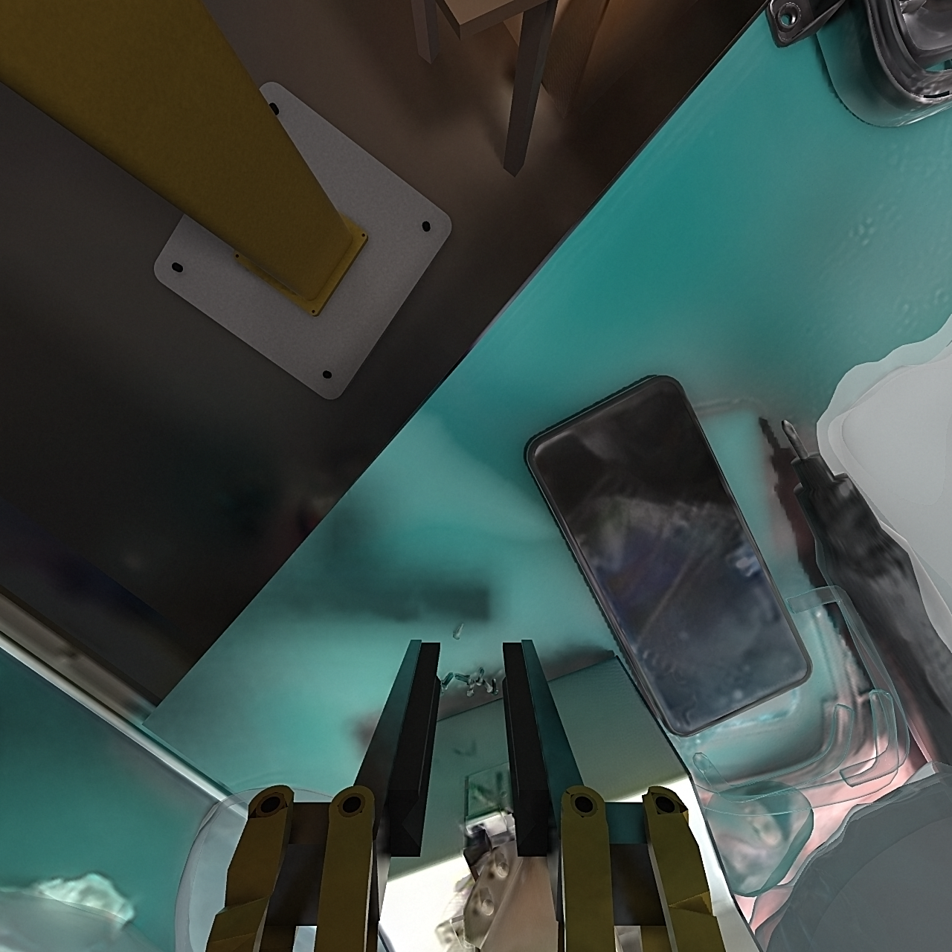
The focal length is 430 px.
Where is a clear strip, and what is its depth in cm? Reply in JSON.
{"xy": [890, 748], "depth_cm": 21.4}
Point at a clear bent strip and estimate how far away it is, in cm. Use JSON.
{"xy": [869, 658], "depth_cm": 20.8}
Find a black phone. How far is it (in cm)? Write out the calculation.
Position in the image: (665, 596)
Endpoints: (595, 406), (747, 710)
Size in pixels = sqrt((747 - 595)^2 + (710 - 406)^2) = 340 px
Physical size: about 17.1 cm
Distance from the camera = focal length * physical size / size in pixels = 430 * 17.1 / 340 = 21.6 cm
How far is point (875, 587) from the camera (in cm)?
19.3
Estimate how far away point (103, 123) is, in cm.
36.0
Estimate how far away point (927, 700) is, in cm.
20.2
